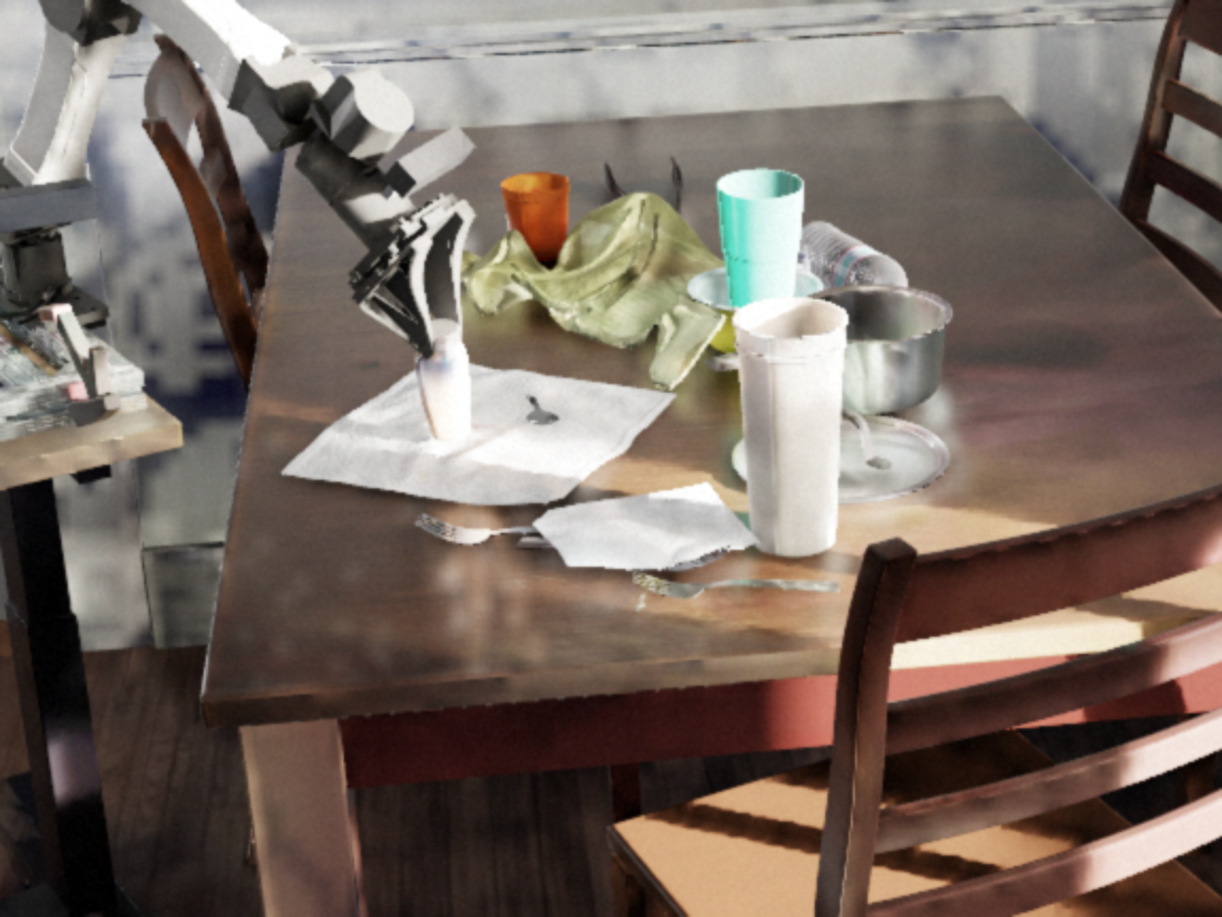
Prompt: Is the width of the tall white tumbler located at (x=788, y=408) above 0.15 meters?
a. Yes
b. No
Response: b

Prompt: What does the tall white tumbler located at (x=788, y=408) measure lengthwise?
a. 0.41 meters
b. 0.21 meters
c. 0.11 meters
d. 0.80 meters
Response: b

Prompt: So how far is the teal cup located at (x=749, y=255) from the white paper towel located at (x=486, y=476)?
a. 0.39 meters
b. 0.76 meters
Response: a

